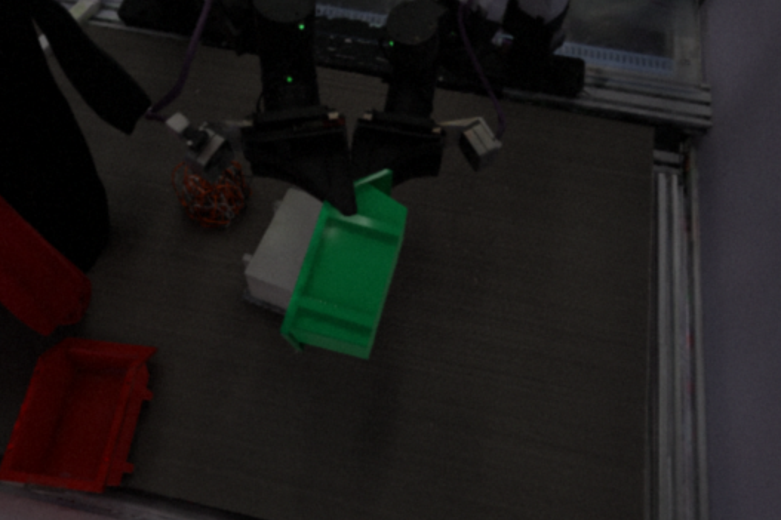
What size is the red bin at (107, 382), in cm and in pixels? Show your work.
True size ≈ 18.4 cm
Edge pixels: (59, 493), (99, 341)
Apparent size = √((99 - 59)² + (493 - 341)²) = 157 px
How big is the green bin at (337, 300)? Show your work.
True size ≈ 17.7 cm
Edge pixels: (323, 348), (374, 173)
Apparent size = √((374 - 323)² + (348 - 173)²) = 182 px
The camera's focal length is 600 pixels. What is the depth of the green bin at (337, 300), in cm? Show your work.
Depth = focal length × true size / apparent size = 600 × 17.7 / 182 = 58.4 cm
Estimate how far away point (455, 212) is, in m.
0.91
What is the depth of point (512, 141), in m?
0.96
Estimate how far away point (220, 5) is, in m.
0.61
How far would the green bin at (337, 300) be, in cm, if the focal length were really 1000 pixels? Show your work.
Depth = focal length × true size / apparent size = 1000 × 17.7 / 182 = 97.3 cm
